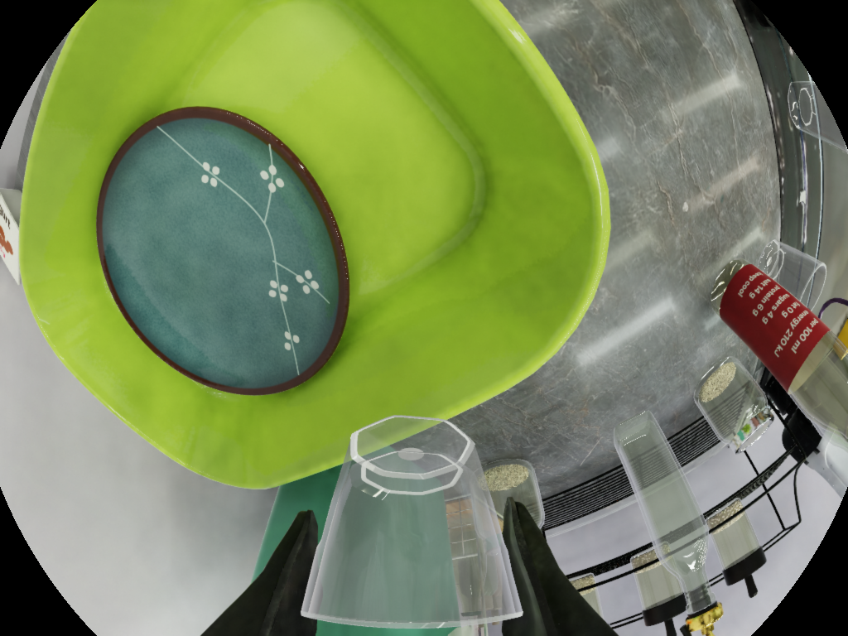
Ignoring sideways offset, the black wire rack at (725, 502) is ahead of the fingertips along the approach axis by 0.07 meters.
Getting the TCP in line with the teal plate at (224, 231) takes 0.12 meters left and 0.10 meters up.
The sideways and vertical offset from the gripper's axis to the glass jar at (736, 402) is 0.35 meters right and 0.05 meters down.
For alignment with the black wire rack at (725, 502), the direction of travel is right.
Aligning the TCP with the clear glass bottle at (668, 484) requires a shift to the right.
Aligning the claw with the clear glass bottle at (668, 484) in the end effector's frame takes 0.25 meters right and 0.12 meters down.
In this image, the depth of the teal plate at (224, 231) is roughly 0.17 meters.
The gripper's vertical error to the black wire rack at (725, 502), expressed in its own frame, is 0.17 meters down.
